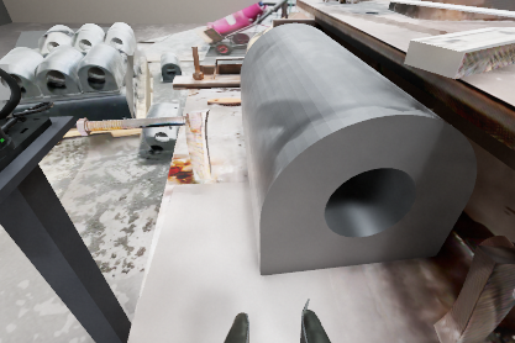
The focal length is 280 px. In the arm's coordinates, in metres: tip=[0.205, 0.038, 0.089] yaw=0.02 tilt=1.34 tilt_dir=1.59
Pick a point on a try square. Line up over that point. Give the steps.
Try square: pixel (495, 51)
Spot straight below the gripper: below the picture
Offset right in the picture ≈ 0.128 m
Offset up in the picture ≈ 0.131 m
Picture right, in the arm's axes = (cos(yaw), sin(yaw)) = (cos(0.02), sin(0.02)) = (1.000, 0.020)
Picture up, in the arm's axes = (-sin(yaw), cos(yaw)) = (-0.020, 1.000)
Move = offset right × picture right + offset up × picture up = 0.128 × (1.000, 0.020) + 0.131 × (-0.020, 1.000) = (0.125, 0.134) m
Goal = tip + move = (0.205, 0.038) + (0.125, 0.134) = (0.330, 0.172) m
Length of the move = √(0.125² + 0.134²) = 0.183 m
Lined up before the move (within 0.02 m)? 0.183 ≥ 0.02, so no
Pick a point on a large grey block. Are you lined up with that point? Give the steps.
Large grey block: pixel (366, 195)
Spot straight below the gripper: below the picture
Offset right in the picture ≈ 0.087 m
Offset up in the picture ≈ 0.155 m
Picture right, in the arm's axes = (cos(yaw), sin(yaw)) = (cos(0.02), sin(0.02)) = (1.000, 0.020)
Picture up, in the arm's axes = (-sin(yaw), cos(yaw)) = (-0.020, 1.000)
Move = offset right × picture right + offset up × picture up = 0.087 × (1.000, 0.020) + 0.155 × (-0.020, 1.000) = (0.084, 0.157) m
Goal = tip + move = (0.205, 0.038) + (0.084, 0.157) = (0.289, 0.195) m
Length of the move = √(0.084² + 0.157²) = 0.178 m
Lined up (within 0.02 m)? 0.178 ≥ 0.02, so no
